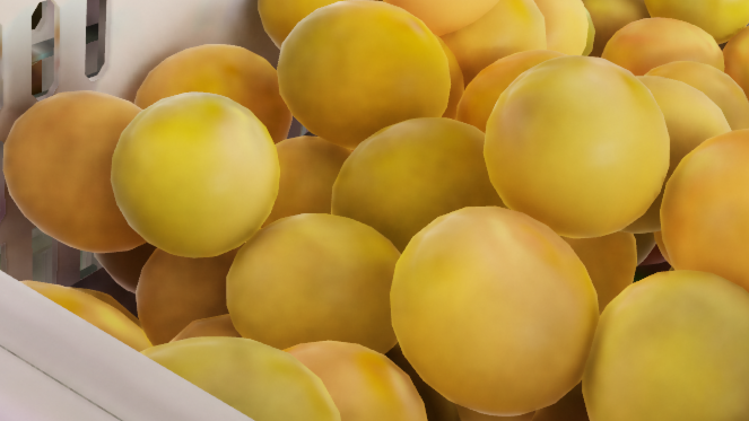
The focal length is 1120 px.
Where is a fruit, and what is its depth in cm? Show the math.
Location: (475, 315)
Edge pixels: (392, 282), (594, 338)
Size in the image = √((594 - 392)² + (338 - 282)²) = 210 px
Actual size ≈ 5.7 cm
Distance from the camera = focal length × actual size / size in the image = 1120 × 5.7 / 210 = 30.4 cm
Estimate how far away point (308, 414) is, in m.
0.234
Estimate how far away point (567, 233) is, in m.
0.324
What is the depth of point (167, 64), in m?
0.416
